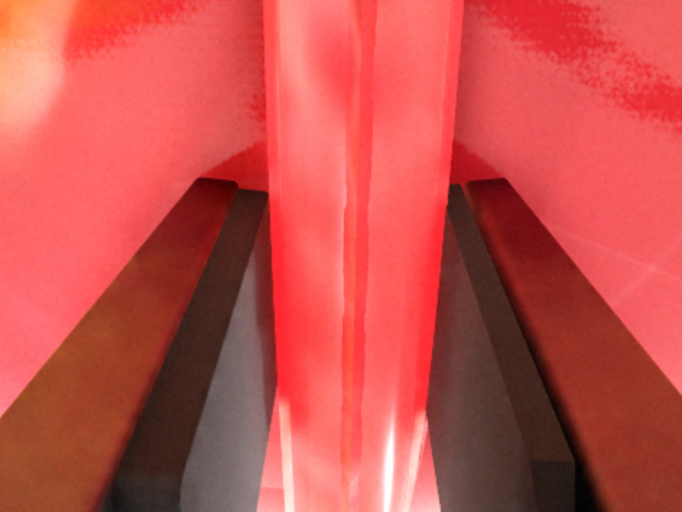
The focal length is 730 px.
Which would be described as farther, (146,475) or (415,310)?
(415,310)

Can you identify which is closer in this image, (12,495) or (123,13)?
(12,495)

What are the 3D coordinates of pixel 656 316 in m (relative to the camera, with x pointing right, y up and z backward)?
(0.036, -0.007, -0.085)

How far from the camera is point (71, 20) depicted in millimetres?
66

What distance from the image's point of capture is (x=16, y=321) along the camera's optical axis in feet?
0.285

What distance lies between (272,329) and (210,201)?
16mm

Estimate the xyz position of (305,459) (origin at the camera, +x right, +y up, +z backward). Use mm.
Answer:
(-3, -19, -67)

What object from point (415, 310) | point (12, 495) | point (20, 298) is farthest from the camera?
point (20, 298)

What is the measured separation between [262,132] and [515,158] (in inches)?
0.93

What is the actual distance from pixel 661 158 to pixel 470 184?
21 mm

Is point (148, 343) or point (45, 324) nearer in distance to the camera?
point (148, 343)

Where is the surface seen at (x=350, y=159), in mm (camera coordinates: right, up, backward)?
(1, 6, -49)

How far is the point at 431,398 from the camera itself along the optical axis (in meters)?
0.071

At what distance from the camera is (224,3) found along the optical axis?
61 millimetres

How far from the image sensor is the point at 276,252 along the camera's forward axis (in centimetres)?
6.4

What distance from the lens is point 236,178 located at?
0.221 ft

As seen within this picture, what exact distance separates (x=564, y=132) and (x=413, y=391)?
2.8 cm

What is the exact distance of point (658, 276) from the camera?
0.267ft

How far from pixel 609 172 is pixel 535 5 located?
19 millimetres

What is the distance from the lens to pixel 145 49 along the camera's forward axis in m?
0.064

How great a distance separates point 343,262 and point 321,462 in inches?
0.87

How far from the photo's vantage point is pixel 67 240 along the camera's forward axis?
0.253 feet

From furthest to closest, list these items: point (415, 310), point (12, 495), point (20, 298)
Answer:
point (20, 298) > point (415, 310) > point (12, 495)
